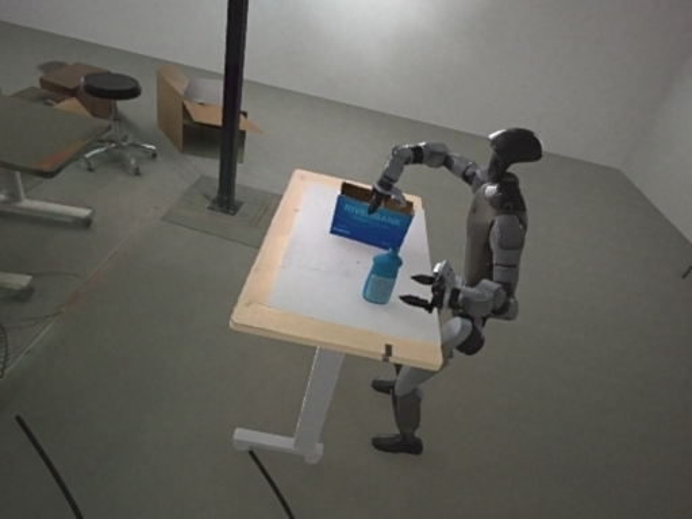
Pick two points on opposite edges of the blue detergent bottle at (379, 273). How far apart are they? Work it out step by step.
True span ≈ 7.6 cm
Edge pixels: (370, 270), (395, 279)
Apparent span = √((395 − 370)² + (279 − 270)²) = 27 px
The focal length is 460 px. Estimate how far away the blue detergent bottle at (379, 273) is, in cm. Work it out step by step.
Distance from the camera = focal length × true span / apparent span = 460 × 7.6 / 27 = 129.5 cm
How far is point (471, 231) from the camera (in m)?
1.331
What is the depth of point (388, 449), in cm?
178.7
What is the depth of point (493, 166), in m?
1.229
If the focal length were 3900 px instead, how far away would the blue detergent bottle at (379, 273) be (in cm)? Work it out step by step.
Distance from the camera = focal length × true span / apparent span = 3900 × 7.6 / 27 = 1097.8 cm
